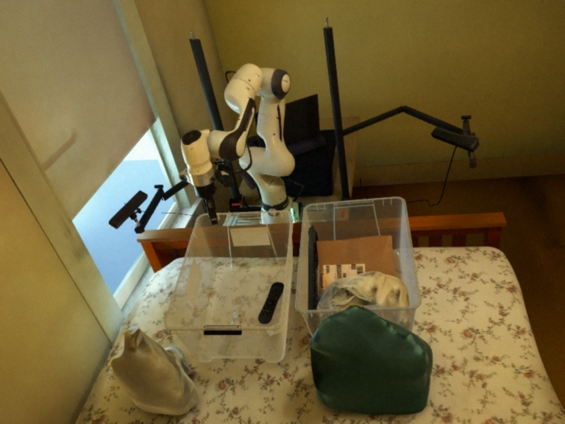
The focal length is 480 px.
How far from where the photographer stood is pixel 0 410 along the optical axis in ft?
4.971

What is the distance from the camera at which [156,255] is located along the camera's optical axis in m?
2.233

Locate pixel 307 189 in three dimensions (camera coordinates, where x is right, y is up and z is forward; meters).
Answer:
(0.127, 0.112, 2.411)

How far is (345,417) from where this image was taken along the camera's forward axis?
1.482m

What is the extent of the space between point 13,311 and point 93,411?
0.429m

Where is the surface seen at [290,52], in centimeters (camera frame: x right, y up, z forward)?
(5.6, 104.7, 316.6)

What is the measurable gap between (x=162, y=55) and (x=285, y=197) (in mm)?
1057

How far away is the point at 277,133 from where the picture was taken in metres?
1.977

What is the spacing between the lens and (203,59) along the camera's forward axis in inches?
81.26

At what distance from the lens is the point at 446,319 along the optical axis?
5.535 ft

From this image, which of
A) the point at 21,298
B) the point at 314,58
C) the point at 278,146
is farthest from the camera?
the point at 314,58

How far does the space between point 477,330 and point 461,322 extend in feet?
0.197

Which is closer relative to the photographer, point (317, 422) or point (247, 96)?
point (317, 422)

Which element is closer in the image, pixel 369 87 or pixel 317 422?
pixel 317 422

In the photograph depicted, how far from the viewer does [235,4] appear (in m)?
3.021

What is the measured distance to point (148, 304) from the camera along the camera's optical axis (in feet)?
6.495

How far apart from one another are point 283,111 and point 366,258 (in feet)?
2.272
